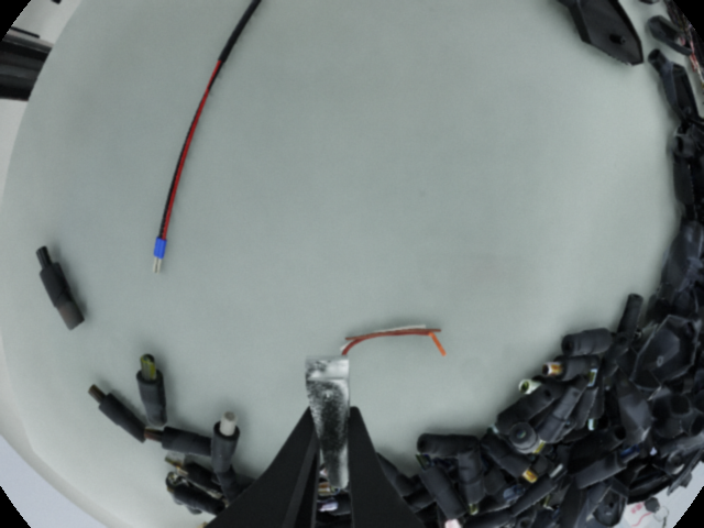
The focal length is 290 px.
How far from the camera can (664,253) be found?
0.457 ft

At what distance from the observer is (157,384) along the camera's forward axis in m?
0.131

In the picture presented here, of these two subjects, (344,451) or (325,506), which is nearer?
(344,451)

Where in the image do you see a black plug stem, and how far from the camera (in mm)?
(226, 428), 140 mm

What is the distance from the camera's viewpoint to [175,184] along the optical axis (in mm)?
111

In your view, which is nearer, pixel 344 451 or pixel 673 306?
pixel 344 451

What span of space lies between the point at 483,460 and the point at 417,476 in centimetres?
5.4

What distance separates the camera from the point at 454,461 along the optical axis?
0.157 meters

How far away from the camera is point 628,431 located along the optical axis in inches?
4.75

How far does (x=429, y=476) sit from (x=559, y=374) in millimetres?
110

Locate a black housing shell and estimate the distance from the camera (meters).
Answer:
(585, 39), 0.091 meters

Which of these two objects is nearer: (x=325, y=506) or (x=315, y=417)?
(x=315, y=417)

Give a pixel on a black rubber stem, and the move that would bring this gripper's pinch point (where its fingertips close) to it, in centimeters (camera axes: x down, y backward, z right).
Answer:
(133, 427), offset (6.8, -5.5, -15.4)

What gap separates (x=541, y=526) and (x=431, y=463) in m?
0.150

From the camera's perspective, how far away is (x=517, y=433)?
0.434 ft

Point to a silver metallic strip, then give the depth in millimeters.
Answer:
(332, 372), 73 millimeters

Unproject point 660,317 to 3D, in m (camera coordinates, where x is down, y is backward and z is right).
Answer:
(0.045, -0.138, 0.262)

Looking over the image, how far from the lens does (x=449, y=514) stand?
0.421 feet

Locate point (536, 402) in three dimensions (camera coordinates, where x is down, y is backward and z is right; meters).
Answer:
(0.084, -0.136, 0.113)

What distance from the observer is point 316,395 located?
2.81 inches

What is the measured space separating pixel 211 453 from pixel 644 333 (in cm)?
33.7
